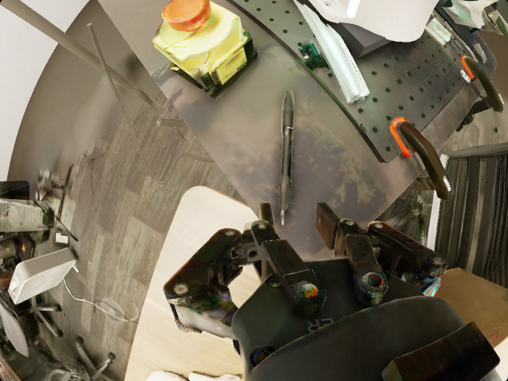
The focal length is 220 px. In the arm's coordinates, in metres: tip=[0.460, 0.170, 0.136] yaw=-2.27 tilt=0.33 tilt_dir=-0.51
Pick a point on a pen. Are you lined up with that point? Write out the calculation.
Pen: pixel (287, 149)
Where the gripper would land: (288, 208)
Offset right in the picture ≈ -0.001 m
Offset up in the picture ≈ 0.058 m
Picture right, in the arm's axes = (cos(yaw), sin(yaw)) = (cos(-2.27), sin(-2.27)) = (-0.644, -0.765)
Picture up, in the arm's axes = (-sin(yaw), cos(yaw)) = (0.765, -0.644)
Move = offset right × picture right + offset up × picture up = -0.001 × (-0.644, -0.765) + 0.058 × (0.765, -0.644) = (0.045, -0.037) m
Goal = tip + move = (0.460, 0.170) + (0.045, -0.037) = (0.505, 0.133) m
Distance to move = √(0.045² + (-0.037)²) = 0.058 m
Lined up (within 0.02 m)? 0.058 ≥ 0.02, so no
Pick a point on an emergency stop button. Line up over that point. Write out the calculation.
Emergency stop button: pixel (200, 32)
Where the gripper would land: (288, 208)
Offset right in the picture ≈ -0.079 m
Offset up in the picture ≈ 0.162 m
Picture right, in the arm's axes = (cos(yaw), sin(yaw)) = (cos(-2.27), sin(-2.27)) = (-0.644, -0.765)
Picture up, in the arm's axes = (-sin(yaw), cos(yaw)) = (0.765, -0.644)
Move = offset right × picture right + offset up × picture up = -0.079 × (-0.644, -0.765) + 0.162 × (0.765, -0.644) = (0.175, -0.044) m
Goal = tip + move = (0.460, 0.170) + (0.175, -0.044) = (0.635, 0.126) m
Distance to move = √(0.175² + (-0.044)²) = 0.180 m
Lined up to begin with (within 0.02 m)? 0.180 ≥ 0.02, so no
